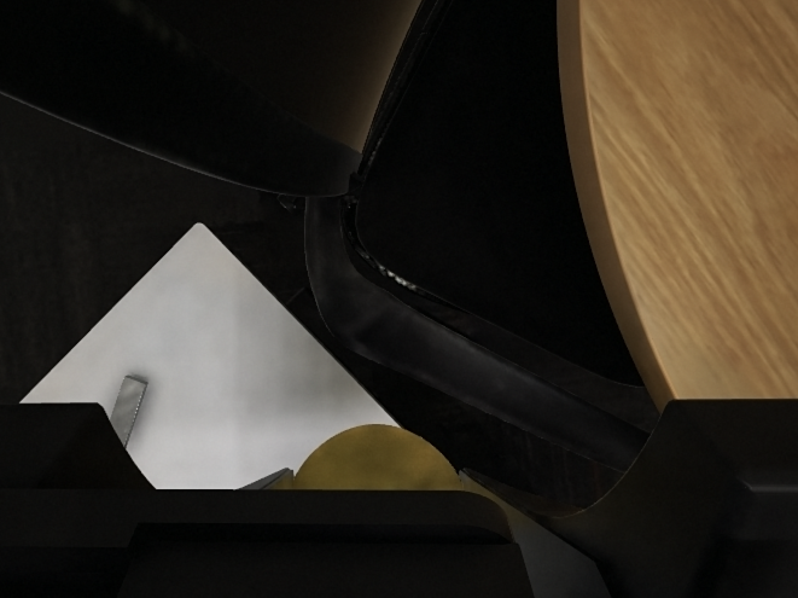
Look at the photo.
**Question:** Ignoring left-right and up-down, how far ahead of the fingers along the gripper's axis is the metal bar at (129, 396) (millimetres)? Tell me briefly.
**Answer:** 59mm along the approach axis.

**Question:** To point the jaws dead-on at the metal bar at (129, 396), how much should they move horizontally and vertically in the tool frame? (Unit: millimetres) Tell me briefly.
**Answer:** You'd move 104mm to the left and 24mm down.

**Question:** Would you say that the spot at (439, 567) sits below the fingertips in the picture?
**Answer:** Yes.

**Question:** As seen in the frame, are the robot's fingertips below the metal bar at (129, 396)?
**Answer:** Yes.

